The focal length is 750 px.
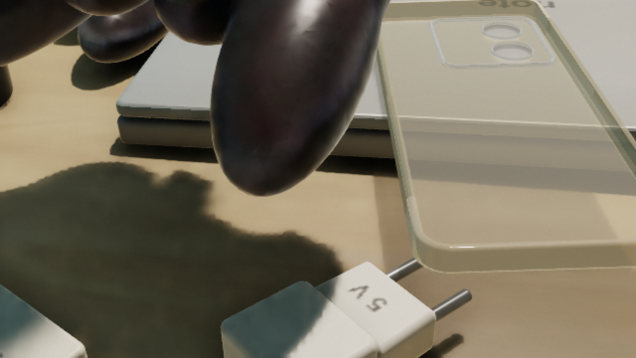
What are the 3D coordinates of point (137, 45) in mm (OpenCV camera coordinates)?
(-88, -65, 368)

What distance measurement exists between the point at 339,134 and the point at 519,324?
0.297ft

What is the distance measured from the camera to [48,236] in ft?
0.883

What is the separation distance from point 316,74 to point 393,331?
7.3 centimetres

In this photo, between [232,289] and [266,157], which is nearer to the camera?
[266,157]

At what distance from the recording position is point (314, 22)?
0.605ft

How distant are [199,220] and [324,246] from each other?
48mm

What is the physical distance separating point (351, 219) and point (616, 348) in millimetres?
99

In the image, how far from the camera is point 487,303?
0.783 ft

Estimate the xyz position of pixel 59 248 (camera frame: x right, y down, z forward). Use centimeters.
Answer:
(-9.1, 2.4, 26.4)

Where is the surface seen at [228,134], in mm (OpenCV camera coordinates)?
(-21, -10, 178)

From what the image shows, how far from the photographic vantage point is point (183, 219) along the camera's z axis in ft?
0.907

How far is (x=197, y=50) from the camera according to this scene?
346mm

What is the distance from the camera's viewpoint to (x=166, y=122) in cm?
30.8

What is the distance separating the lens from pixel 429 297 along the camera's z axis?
241 mm

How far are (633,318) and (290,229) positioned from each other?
0.384 feet

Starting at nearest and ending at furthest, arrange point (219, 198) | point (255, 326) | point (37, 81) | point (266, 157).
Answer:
point (266, 157)
point (255, 326)
point (219, 198)
point (37, 81)

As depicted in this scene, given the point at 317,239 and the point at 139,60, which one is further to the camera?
the point at 139,60

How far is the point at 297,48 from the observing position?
0.592 feet

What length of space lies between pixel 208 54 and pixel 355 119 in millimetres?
88

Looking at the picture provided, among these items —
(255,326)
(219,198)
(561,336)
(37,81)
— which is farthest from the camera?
(37,81)

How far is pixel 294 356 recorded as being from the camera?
191 mm

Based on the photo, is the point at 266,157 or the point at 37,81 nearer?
the point at 266,157
